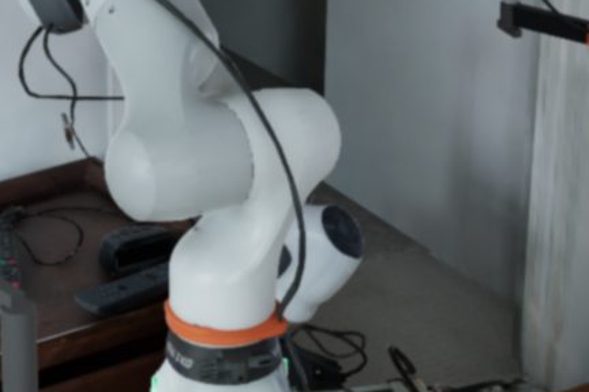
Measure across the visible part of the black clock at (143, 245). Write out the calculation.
Real size ≈ 10.1 cm
Endpoints: (98, 258), (173, 238)
Apparent size = √((173 - 98)² + (258 - 238)²) = 78 px
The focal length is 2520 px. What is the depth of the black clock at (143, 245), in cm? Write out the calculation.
Distance from the camera = focal length × real size / apparent size = 2520 × 10.1 / 78 = 326.3 cm
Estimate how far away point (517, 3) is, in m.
2.89
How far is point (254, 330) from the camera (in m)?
2.57
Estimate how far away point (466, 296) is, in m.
4.62
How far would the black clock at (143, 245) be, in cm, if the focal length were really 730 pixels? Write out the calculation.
Distance from the camera = focal length × real size / apparent size = 730 × 10.1 / 78 = 94.5 cm
